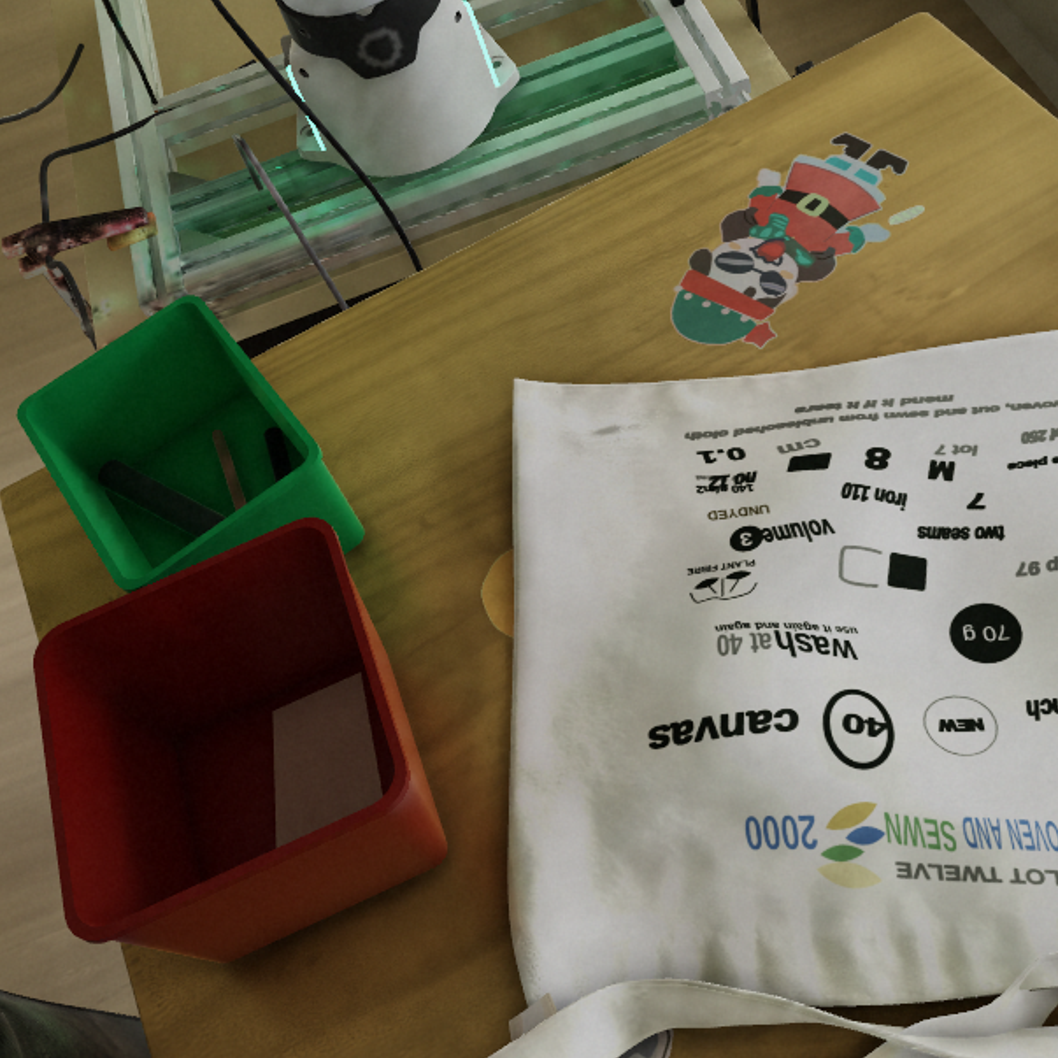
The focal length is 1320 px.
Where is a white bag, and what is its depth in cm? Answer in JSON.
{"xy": [785, 609], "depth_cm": 56.7}
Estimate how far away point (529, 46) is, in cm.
117.5
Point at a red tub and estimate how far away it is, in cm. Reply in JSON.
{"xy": [113, 727], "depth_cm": 55.5}
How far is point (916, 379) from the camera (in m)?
0.630
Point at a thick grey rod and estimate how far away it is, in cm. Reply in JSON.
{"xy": [155, 493], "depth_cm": 66.6}
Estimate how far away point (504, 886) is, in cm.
53.9
